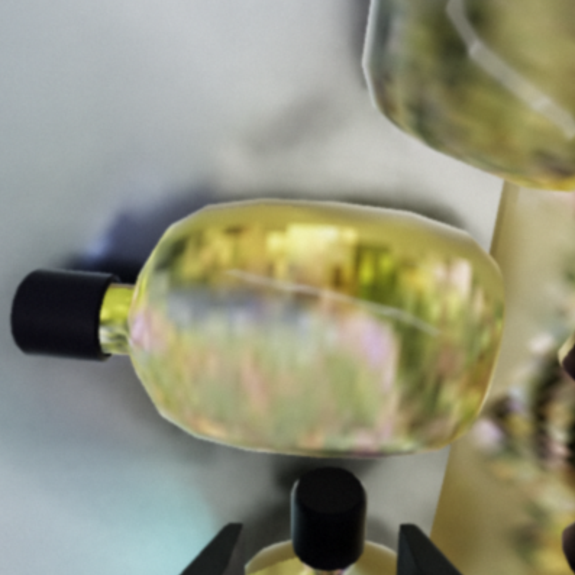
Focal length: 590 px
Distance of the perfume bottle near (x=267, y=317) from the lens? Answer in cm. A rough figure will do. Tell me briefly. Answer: The distance between the lens and the perfume bottle near (x=267, y=317) is 9 cm.
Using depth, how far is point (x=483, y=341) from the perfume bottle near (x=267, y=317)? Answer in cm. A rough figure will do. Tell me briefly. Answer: The vector from point (x=483, y=341) to the perfume bottle near (x=267, y=317) has a length of 3 cm.
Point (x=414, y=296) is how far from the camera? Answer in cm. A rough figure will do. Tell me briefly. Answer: Point (x=414, y=296) lies at roughly 9 cm from the camera.
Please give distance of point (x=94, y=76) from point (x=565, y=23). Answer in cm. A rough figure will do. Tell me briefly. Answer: Straight-line distance, point (x=94, y=76) to point (x=565, y=23): 7 cm.
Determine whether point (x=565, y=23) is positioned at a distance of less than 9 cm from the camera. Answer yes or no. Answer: Yes
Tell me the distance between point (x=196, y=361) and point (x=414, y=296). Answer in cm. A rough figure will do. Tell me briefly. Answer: The direct distance between point (x=196, y=361) and point (x=414, y=296) works out to 4 cm.
